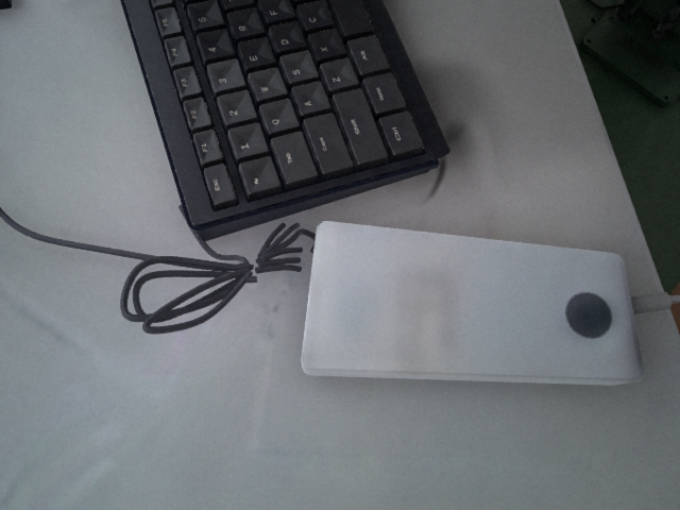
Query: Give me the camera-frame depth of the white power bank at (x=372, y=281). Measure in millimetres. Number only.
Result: 261
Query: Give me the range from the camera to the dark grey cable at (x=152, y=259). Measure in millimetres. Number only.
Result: 242
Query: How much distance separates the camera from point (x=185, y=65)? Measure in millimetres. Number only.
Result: 294
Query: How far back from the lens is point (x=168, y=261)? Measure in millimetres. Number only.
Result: 245
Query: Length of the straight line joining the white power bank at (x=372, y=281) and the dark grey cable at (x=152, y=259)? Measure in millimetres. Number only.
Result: 96
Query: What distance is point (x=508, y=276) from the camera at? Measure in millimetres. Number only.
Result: 264
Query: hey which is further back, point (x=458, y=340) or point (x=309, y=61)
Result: point (x=309, y=61)
